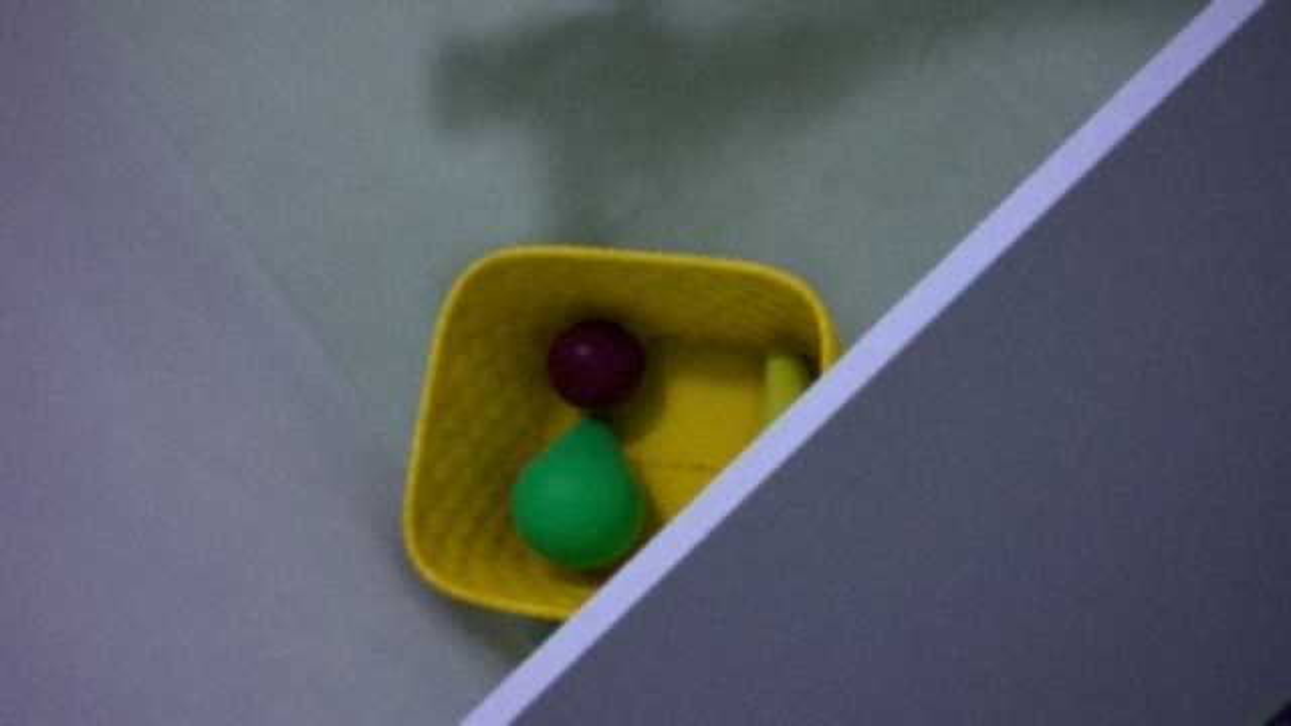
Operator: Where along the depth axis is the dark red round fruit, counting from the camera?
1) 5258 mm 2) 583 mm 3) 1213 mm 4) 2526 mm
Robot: 3
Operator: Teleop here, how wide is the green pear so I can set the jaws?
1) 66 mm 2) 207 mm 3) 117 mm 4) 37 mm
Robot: 1
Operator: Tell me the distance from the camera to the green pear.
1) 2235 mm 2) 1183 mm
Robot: 2
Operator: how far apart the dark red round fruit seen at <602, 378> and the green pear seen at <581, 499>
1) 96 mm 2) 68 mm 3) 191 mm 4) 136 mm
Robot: 2
